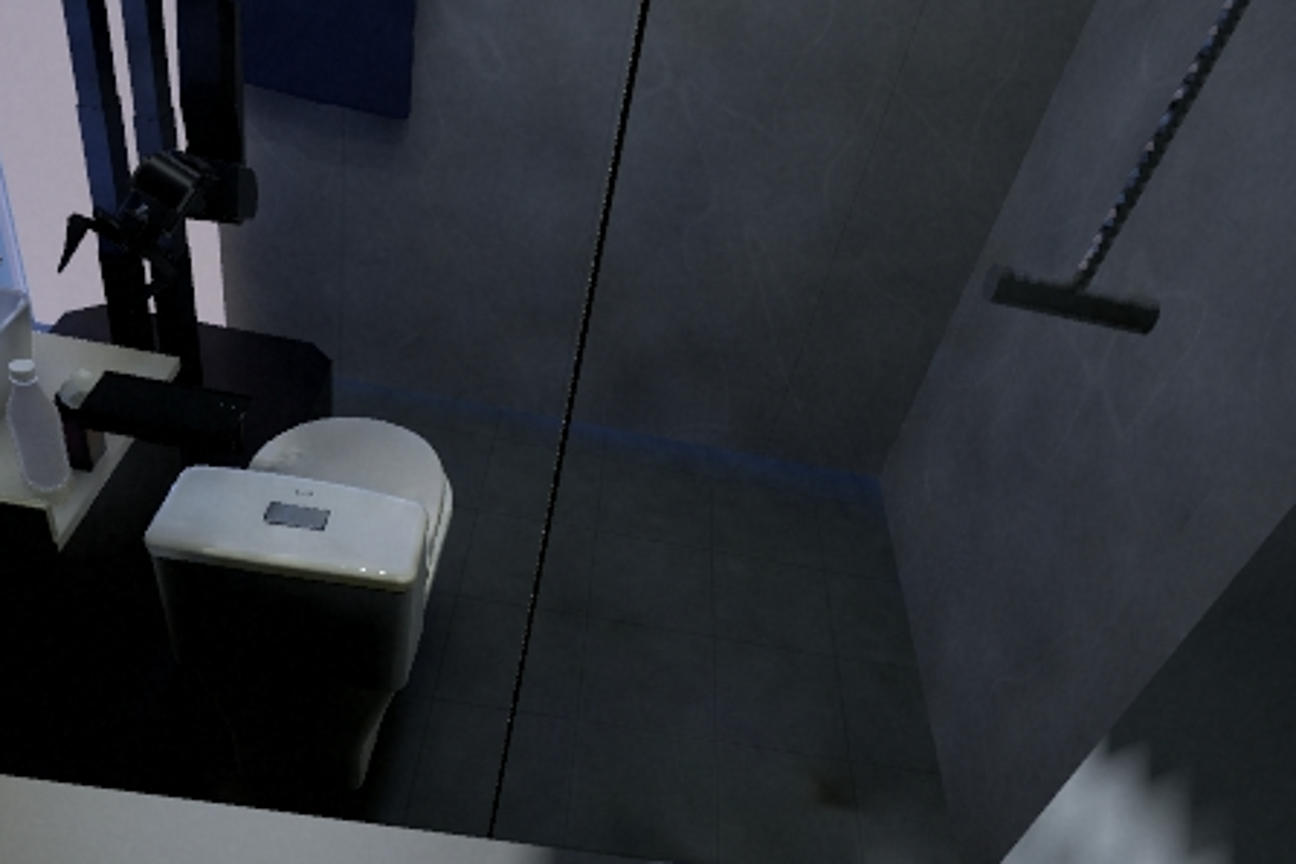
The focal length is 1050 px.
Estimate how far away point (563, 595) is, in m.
2.446
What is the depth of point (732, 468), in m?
2.949
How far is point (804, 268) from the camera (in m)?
2.620
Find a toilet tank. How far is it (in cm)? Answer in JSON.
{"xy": [239, 619], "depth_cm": 157.2}
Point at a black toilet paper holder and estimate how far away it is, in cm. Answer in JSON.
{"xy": [146, 410], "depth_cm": 132.0}
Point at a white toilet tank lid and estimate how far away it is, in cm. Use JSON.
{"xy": [363, 549], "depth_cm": 153.2}
